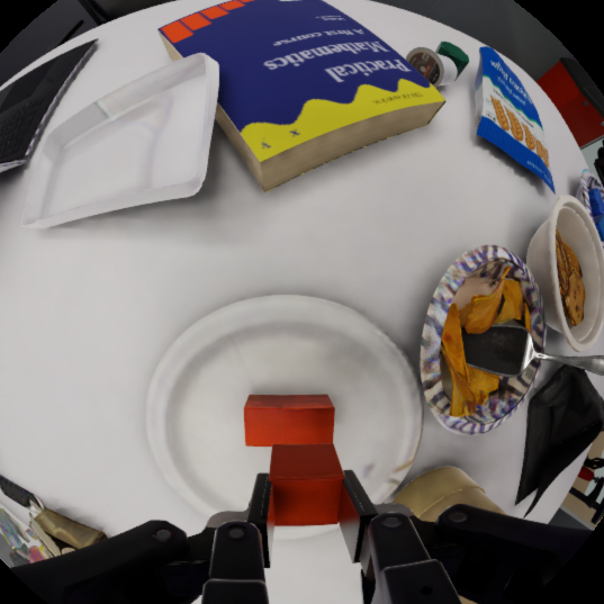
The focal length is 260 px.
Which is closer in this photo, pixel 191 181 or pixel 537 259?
pixel 191 181

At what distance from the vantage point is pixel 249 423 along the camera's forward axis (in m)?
0.154

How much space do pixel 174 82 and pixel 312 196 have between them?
147 millimetres

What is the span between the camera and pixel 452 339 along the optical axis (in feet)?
0.582

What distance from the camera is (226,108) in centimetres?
14.0

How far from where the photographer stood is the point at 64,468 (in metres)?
0.166

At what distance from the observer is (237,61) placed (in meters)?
0.141

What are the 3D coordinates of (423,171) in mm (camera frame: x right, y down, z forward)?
(110, -116, 198)

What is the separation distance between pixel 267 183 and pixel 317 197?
0.040 m

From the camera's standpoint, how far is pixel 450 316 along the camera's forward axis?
175 millimetres

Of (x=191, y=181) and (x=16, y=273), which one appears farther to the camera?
(x=16, y=273)

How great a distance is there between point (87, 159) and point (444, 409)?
0.361 metres

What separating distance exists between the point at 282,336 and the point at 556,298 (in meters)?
0.227

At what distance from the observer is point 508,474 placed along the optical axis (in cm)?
20.3

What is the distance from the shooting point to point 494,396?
0.183 m

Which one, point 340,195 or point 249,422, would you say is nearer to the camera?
point 249,422

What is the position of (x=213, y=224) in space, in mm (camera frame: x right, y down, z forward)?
(-66, -59, 185)
